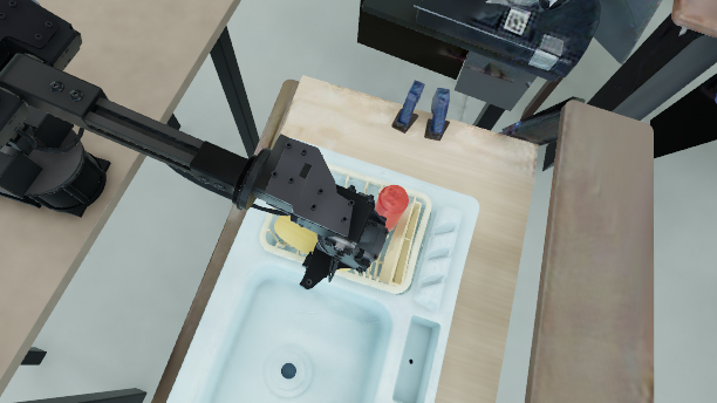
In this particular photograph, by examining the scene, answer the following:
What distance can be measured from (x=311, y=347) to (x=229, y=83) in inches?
26.17

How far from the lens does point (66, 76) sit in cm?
31.4

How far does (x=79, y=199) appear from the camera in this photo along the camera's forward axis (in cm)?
60.2

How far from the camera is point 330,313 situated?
560mm

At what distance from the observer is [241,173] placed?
0.312m

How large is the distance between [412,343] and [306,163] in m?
0.309

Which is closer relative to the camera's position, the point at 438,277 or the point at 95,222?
the point at 438,277

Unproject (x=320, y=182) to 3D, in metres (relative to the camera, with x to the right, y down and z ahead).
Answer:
(-0.027, -0.014, 0.320)

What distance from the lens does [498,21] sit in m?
0.834

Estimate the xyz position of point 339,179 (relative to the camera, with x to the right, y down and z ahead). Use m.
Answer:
(-0.024, -0.027, 0.567)

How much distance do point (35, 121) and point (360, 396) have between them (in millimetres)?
490

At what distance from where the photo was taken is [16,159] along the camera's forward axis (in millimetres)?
510

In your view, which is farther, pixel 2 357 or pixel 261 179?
pixel 2 357

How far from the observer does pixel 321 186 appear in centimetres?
32.0

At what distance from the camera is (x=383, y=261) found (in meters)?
0.563

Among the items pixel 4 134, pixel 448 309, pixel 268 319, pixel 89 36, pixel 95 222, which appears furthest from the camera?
pixel 89 36

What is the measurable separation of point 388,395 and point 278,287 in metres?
0.185
